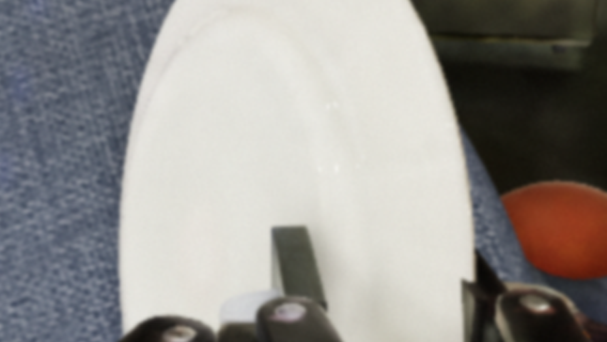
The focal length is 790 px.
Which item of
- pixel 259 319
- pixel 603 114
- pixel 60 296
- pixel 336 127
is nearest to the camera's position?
pixel 259 319

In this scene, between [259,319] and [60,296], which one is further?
[60,296]

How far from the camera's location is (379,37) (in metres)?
0.170

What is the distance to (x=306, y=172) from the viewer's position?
17.5 centimetres

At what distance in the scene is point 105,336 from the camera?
0.997 feet

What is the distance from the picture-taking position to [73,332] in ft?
1.001

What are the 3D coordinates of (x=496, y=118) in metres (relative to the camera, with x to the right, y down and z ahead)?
(0.247, -0.066, 1.038)

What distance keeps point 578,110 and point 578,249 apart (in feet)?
1.635

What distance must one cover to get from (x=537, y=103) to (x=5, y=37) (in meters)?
0.825

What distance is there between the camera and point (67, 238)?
0.313 m

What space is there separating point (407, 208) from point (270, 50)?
0.190 feet

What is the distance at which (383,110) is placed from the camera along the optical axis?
166mm

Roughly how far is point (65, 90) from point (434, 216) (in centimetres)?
21.7

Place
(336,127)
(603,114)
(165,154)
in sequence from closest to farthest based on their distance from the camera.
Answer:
(336,127) < (165,154) < (603,114)

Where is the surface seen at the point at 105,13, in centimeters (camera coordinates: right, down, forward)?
(-8.3, -6.6, 33.2)

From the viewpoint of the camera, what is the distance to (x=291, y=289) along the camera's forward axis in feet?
0.466

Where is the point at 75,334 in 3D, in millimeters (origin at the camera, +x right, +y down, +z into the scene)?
(-90, 65, 305)

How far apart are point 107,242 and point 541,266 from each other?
1.204 ft

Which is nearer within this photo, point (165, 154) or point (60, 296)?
point (165, 154)

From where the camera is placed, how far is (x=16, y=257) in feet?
1.025

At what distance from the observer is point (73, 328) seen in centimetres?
30.5

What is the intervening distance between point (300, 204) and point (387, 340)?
3.7 centimetres

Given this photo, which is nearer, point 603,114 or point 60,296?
point 60,296
